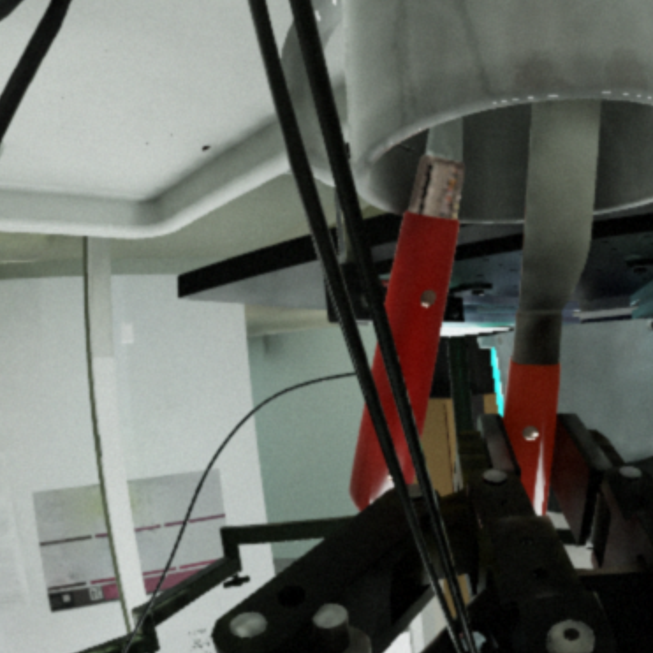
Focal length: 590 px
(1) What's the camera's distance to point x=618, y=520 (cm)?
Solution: 10.4
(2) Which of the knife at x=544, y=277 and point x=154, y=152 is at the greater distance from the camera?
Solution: point x=154, y=152
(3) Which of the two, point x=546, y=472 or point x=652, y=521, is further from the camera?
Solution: point x=546, y=472
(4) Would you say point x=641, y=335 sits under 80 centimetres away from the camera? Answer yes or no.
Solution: Yes
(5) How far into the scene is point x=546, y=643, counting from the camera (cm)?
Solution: 6.4
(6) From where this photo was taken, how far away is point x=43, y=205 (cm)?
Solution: 33.7
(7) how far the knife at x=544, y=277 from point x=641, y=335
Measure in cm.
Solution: 28.9
